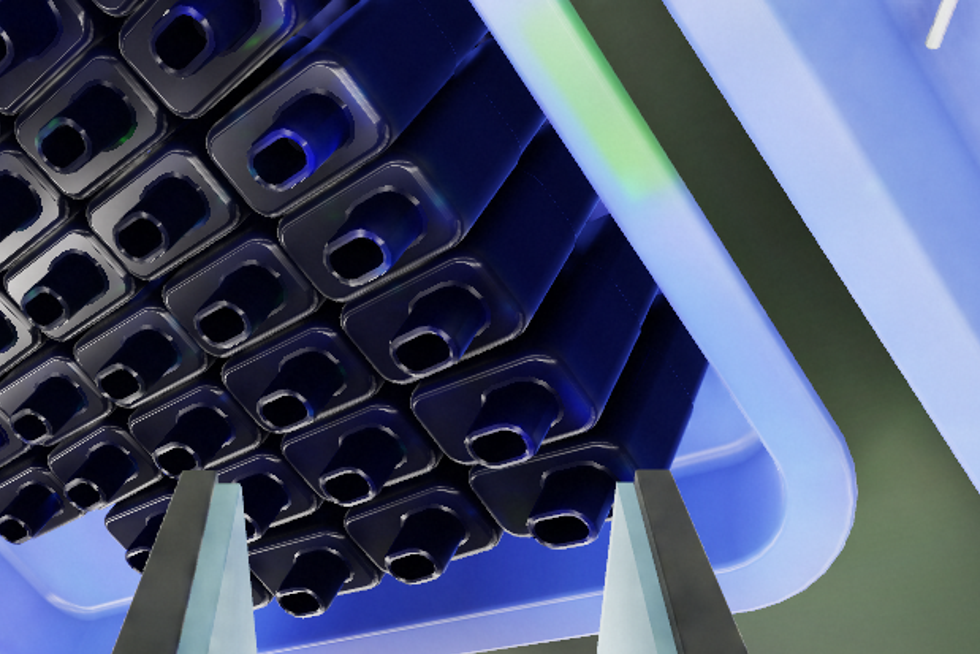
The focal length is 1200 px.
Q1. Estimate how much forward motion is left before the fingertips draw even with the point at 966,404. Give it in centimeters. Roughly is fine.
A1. 8 cm.

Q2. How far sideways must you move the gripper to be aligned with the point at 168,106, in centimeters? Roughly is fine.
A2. Left: 5 cm.

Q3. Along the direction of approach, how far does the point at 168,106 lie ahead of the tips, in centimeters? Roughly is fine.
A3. 12 cm.

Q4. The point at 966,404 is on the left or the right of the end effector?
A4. Right.

